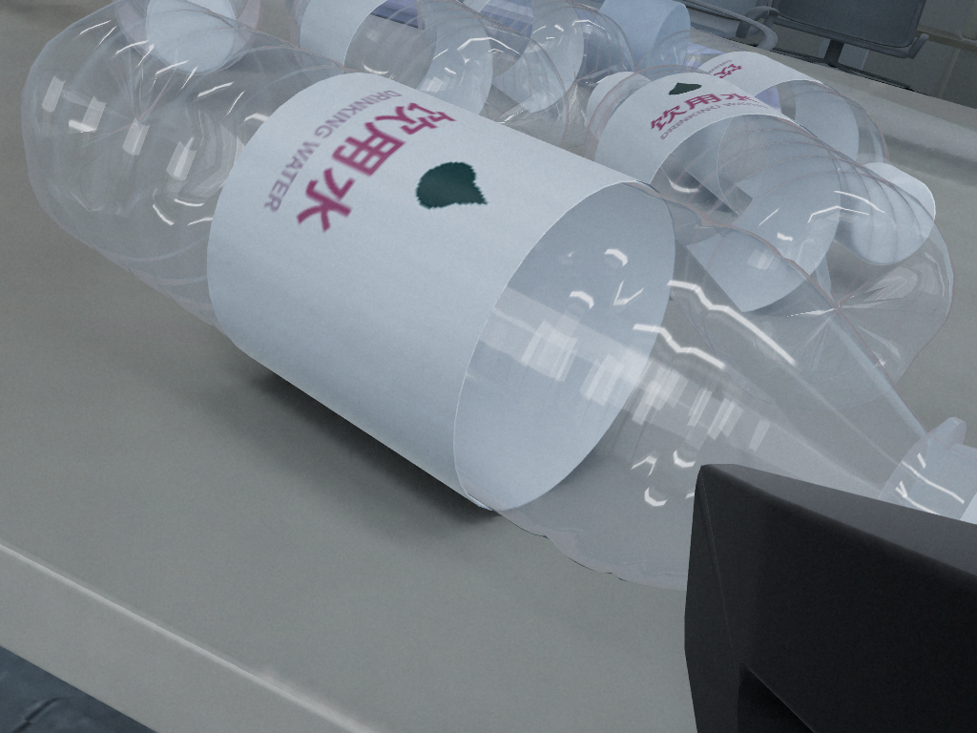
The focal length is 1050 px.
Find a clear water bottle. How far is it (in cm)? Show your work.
Pixel: (362, 261)
Edges: (401, 455), (576, 154)
Span in pixels = sqrt((576 - 401)**2 + (455 - 154)**2) = 348 px
Real span ~ 5.5 cm
Depth = focal length * real span / span in pixels = 1050 * 5.5 / 348 = 16.6 cm
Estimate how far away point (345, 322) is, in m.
0.161
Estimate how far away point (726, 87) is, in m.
0.316
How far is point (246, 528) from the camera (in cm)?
15.8
